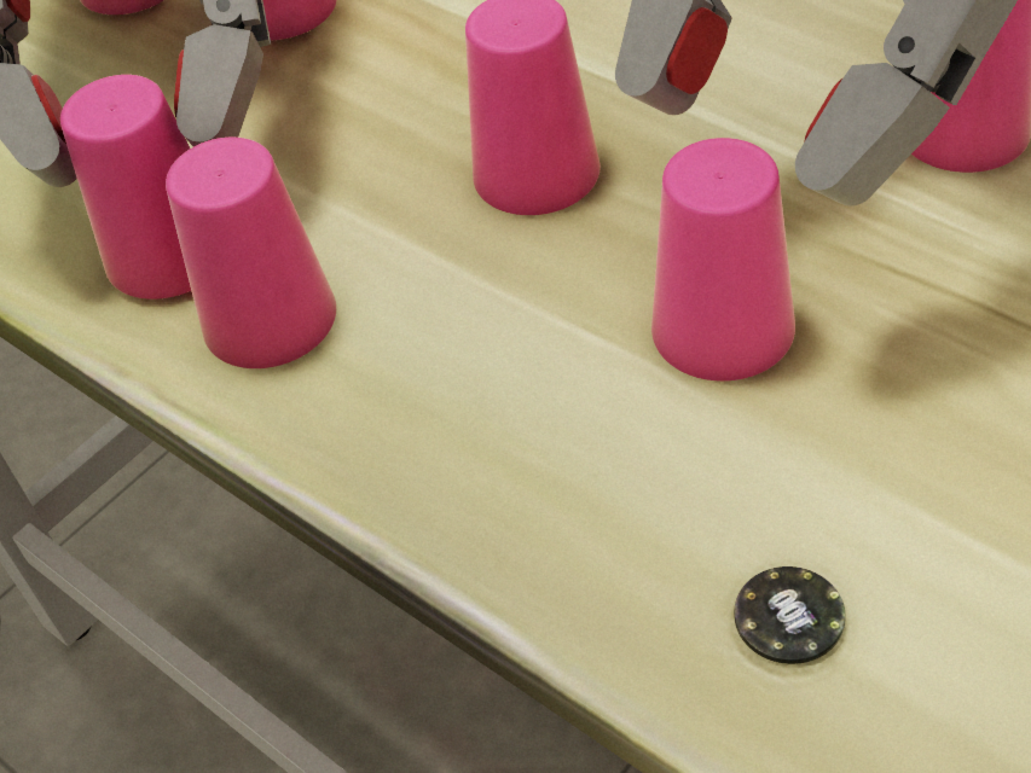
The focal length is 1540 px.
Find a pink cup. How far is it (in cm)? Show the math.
Position in the image: (712, 257)
Opposite edges: (723, 137), (723, 381)
Span in the image = 381 − 137 = 244 px
Physical span ≈ 9.8 cm
Distance = focal length × physical span / span in the image = 1540 × 9.8 / 244 = 61.9 cm
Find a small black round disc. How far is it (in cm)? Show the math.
Position in the image: (800, 604)
Opposite edges: (733, 615), (845, 615)
Span in the image = 845 − 733 = 112 px
Physical span ≈ 3.9 cm
Distance = focal length × physical span / span in the image = 1540 × 3.9 / 112 = 53.6 cm
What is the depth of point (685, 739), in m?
0.521
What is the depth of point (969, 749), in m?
0.508
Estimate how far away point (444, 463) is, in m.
0.609
